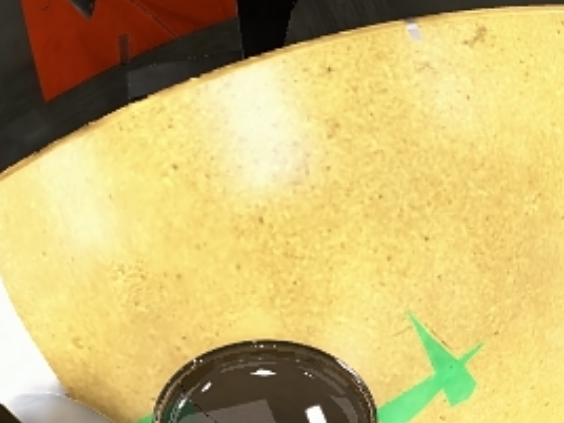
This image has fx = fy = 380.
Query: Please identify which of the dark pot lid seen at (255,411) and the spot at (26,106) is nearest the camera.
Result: The dark pot lid seen at (255,411).
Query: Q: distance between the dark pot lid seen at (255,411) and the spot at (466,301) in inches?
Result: 4.7 in.
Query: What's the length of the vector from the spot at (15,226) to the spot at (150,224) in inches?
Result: 3.0 in.
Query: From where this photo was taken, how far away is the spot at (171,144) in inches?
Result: 6.3 in.
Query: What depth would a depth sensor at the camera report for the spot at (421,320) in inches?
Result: 6.9 in.
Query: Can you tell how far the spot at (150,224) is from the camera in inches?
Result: 6.4 in.
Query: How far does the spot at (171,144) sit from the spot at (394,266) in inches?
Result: 4.6 in.
